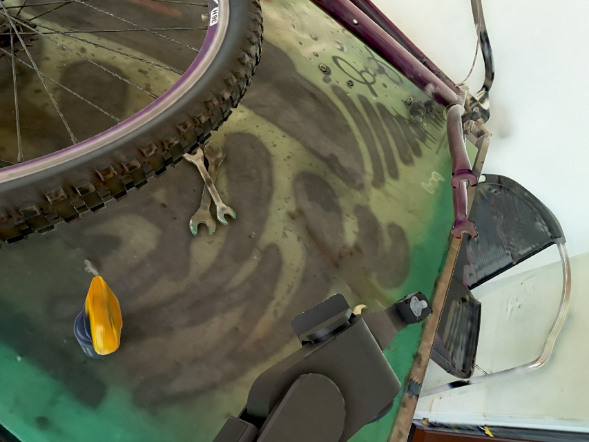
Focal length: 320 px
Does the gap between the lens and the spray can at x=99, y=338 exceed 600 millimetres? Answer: No.
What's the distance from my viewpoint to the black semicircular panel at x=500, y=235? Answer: 1216 millimetres.
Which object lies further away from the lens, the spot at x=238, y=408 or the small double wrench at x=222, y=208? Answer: The small double wrench at x=222, y=208.
